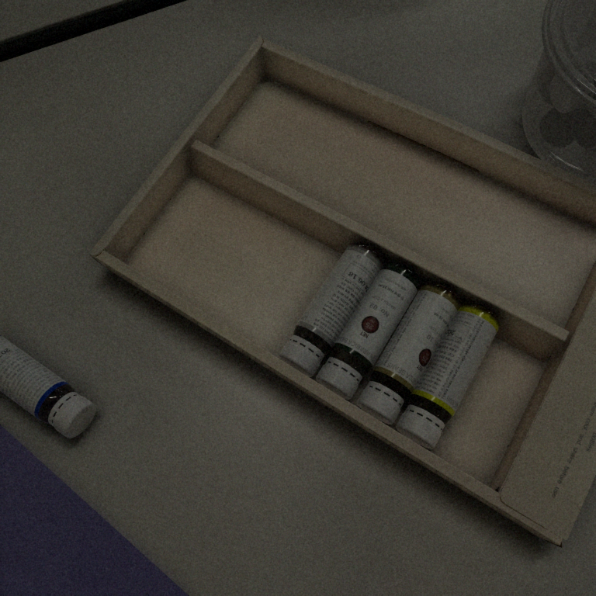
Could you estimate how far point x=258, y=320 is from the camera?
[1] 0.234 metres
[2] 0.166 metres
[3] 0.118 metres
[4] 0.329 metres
4

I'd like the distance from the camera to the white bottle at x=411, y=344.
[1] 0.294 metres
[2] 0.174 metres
1

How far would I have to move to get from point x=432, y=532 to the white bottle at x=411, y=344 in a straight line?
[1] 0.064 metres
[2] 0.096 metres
2

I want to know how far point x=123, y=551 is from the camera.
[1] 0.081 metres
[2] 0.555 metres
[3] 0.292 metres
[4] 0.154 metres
3

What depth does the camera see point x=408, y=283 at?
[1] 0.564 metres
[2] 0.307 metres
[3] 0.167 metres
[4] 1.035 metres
2

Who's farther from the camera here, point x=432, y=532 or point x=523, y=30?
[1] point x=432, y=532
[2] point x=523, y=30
2

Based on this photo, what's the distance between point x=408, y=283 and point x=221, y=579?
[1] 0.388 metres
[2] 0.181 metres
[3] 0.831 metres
2

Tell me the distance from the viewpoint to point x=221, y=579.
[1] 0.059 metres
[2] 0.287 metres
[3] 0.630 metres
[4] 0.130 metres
2

